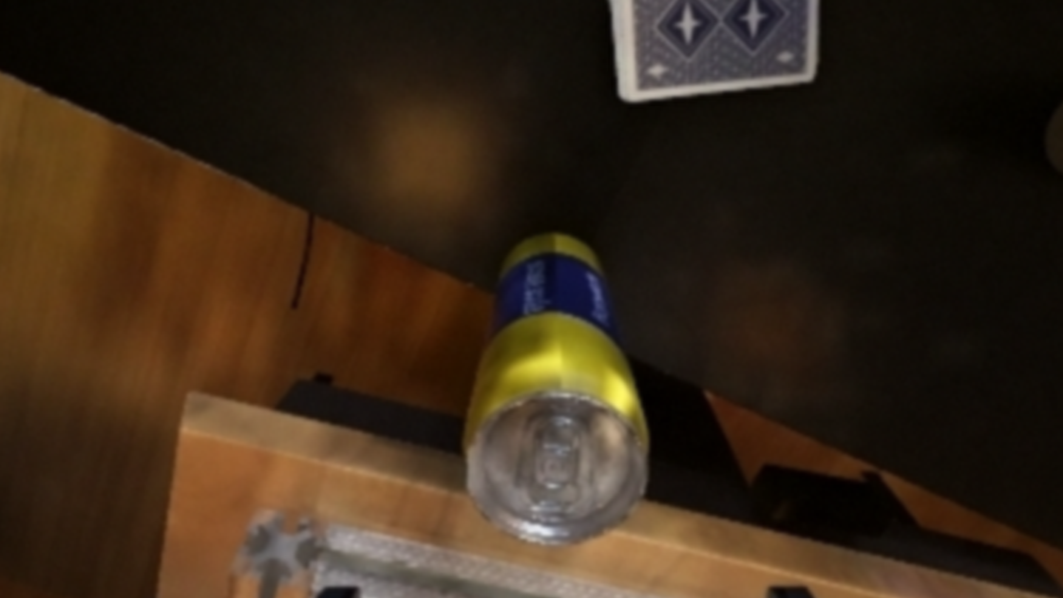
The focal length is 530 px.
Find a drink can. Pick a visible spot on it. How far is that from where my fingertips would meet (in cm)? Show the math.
Where the fingertips would meet: at (562, 579), depth ≈ 12.3 cm
Drink can: at (582, 415), depth ≈ 15.0 cm
Ahead = object depth - fingertip depth = 15.0 - 12.3 = 2.7 cm
Right of the fingertips ≈ 0.7 cm
Down from the fingertips ≈ -2.9 cm
Total distance = sqrt(ahead^2 + right^2 + down^2) = sqrt(2.7^2 + 0.7^2 + (-2.9)^2) = 4.0 cm
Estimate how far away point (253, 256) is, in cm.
107.3
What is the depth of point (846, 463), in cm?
121.7
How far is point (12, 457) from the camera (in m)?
1.210
